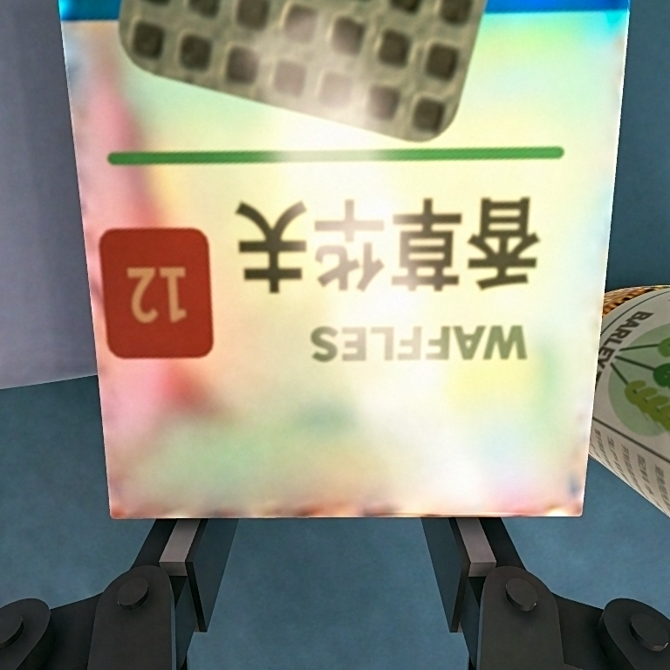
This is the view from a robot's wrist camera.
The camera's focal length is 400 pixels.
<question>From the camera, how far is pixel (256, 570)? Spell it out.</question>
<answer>eighteen centimetres</answer>
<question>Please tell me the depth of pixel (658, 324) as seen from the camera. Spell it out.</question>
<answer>eleven centimetres</answer>
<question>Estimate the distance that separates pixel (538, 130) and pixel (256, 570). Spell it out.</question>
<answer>nineteen centimetres</answer>
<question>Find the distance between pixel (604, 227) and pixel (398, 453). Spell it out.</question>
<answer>six centimetres</answer>
